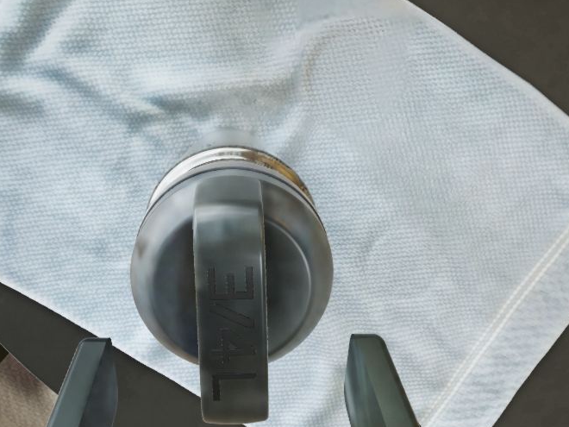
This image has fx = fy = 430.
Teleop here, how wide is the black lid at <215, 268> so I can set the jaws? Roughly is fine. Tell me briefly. 0.07 metres
